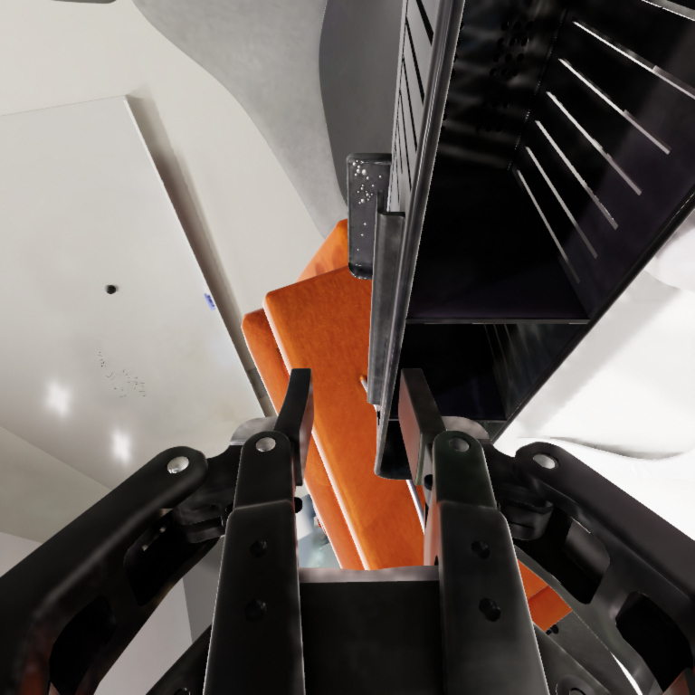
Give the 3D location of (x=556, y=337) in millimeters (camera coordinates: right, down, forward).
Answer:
(74, -4, 124)

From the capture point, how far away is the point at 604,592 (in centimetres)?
6.7

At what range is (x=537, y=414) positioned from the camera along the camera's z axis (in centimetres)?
22.2

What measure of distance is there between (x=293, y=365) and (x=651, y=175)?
48.3 centimetres

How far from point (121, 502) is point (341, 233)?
0.53 metres

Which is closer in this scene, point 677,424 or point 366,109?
point 677,424

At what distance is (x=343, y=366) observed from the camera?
0.55m

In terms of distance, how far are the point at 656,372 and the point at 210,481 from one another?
0.579 ft

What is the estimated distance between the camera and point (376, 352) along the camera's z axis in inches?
6.18

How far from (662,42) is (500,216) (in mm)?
62

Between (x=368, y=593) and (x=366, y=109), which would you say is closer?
(x=368, y=593)

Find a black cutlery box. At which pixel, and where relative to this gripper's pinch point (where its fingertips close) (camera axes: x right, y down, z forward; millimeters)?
[498,254], offset (51, -49, -7)

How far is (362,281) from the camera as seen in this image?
0.56 meters

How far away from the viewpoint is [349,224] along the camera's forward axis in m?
0.21

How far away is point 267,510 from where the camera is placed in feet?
0.21

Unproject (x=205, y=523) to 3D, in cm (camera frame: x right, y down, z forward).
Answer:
(-3.4, 4.2, 8.4)

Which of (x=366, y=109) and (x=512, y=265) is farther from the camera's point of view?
(x=366, y=109)

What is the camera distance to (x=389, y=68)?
0.61m
